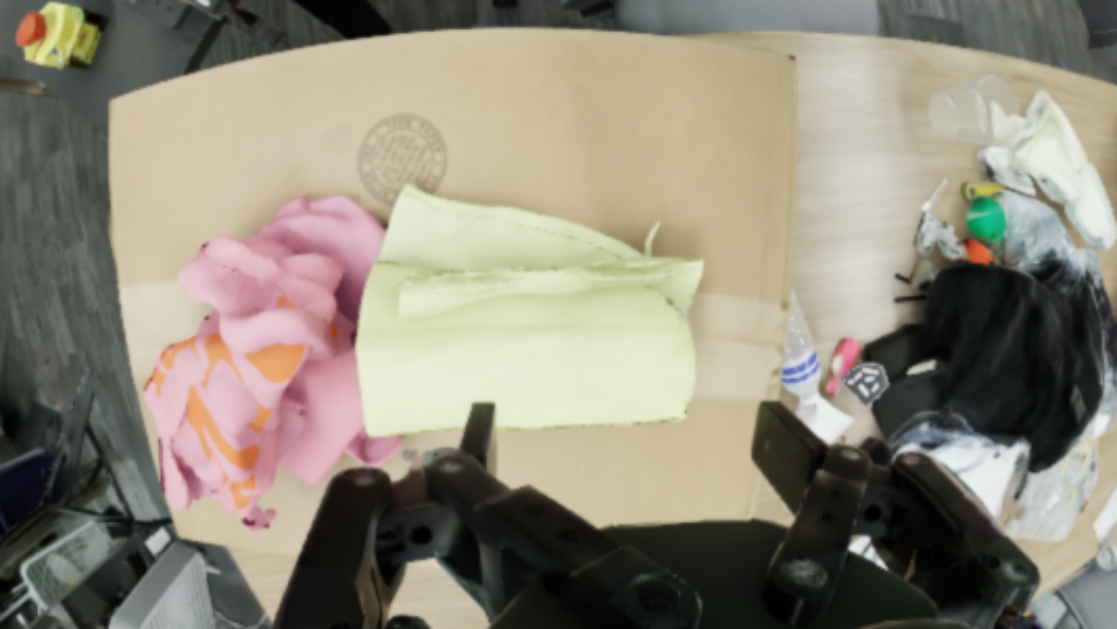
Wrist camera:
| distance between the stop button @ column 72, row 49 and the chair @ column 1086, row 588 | 231 centimeters |
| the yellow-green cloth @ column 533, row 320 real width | 16 centimeters |
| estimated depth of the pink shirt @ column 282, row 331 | 22 centimeters |
